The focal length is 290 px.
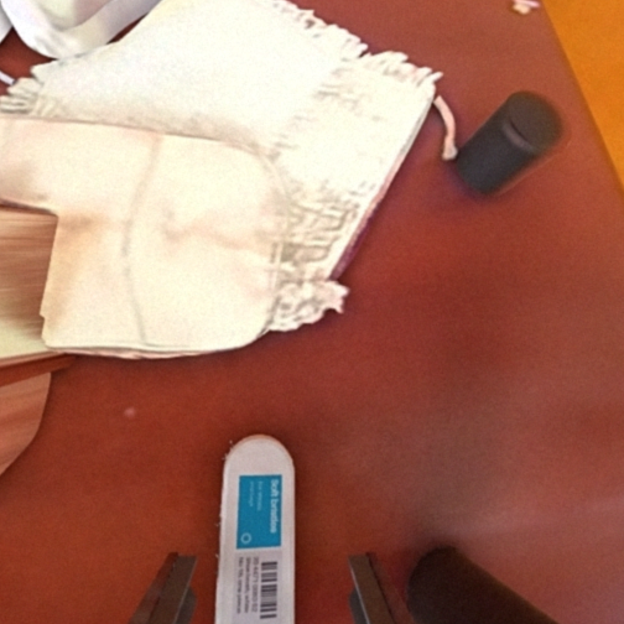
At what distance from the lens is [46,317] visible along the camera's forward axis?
0.414ft

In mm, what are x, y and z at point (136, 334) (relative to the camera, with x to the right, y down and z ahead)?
(-94, 13, 138)

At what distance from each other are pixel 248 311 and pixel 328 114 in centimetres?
16.1

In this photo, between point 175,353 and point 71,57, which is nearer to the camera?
point 175,353

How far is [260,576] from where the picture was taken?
123 mm

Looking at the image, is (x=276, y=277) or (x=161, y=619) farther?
(x=276, y=277)

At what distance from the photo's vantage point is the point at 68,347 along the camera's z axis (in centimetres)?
13.1

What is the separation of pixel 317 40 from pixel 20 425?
32.4 cm

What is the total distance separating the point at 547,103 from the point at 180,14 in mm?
264

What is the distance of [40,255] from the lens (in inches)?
4.73

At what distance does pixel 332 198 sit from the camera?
0.20 m

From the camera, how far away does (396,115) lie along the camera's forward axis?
0.769 ft

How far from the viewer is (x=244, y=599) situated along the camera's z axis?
0.12 meters

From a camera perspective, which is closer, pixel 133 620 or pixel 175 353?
pixel 133 620

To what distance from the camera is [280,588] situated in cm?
12.4

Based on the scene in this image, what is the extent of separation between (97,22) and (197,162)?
5.68 inches

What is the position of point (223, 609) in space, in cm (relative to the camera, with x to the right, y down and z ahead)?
(-4.1, 13.1, 11.6)
